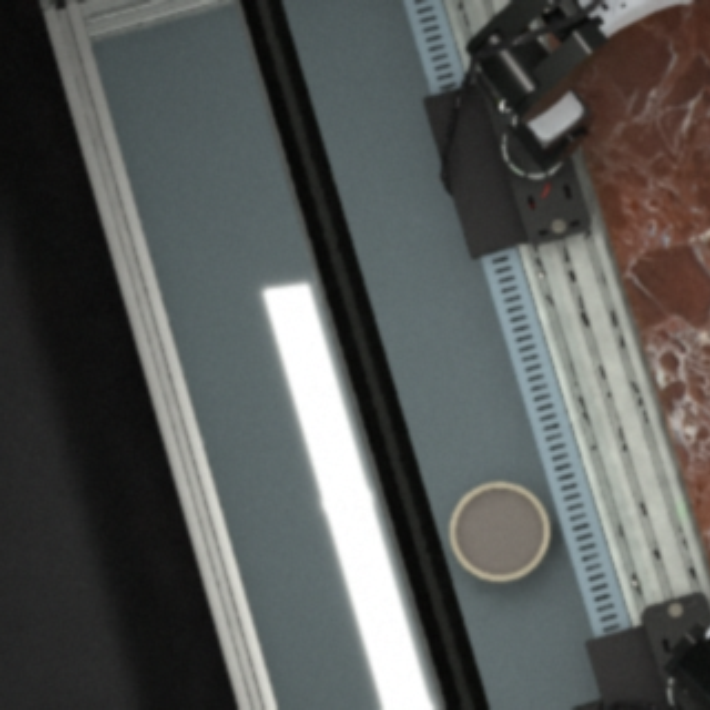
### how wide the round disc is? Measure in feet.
0.3

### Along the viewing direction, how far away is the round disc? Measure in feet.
13.0

